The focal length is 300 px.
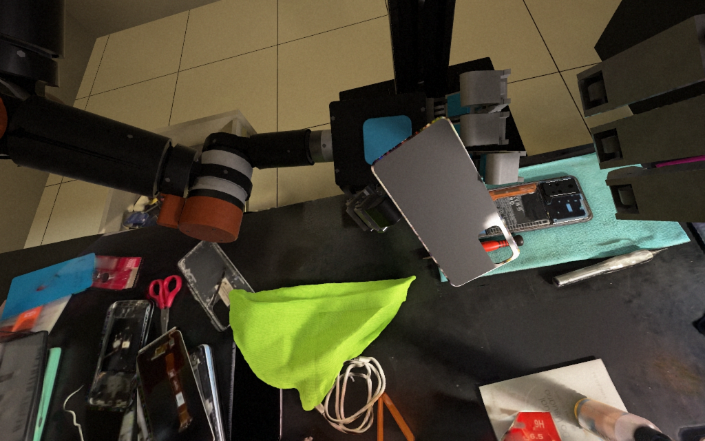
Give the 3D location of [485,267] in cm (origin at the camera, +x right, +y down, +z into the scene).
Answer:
(12.9, 4.6, 29.1)

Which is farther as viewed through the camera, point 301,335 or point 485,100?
point 301,335

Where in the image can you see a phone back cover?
(434, 189)

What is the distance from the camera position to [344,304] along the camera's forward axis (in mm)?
420

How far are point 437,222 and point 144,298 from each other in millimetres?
497

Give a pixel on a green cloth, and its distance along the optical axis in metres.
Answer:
(303,336), 0.421 metres

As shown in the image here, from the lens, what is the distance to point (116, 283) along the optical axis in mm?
519

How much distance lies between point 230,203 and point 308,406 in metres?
0.273

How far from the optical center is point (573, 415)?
33.1cm

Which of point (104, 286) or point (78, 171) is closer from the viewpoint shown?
point (78, 171)

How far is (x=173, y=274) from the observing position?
505mm

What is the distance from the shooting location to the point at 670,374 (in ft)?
1.077

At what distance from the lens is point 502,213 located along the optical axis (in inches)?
16.50

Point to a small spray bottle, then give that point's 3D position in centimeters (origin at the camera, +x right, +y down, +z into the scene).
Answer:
(619, 425), at (22.9, 17.6, 25.8)

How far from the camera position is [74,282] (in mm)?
534

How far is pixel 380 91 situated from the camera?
1.032 m

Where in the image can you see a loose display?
(171, 422)

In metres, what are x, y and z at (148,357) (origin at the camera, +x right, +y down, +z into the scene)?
(-0.291, 0.195, 0.429)

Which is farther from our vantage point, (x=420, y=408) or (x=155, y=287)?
(x=155, y=287)

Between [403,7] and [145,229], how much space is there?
28.12 inches

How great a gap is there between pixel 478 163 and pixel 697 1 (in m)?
1.234

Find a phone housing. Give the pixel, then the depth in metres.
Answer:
(118, 351), 0.470 metres

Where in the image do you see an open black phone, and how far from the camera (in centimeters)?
[522,200], 42.1 centimeters
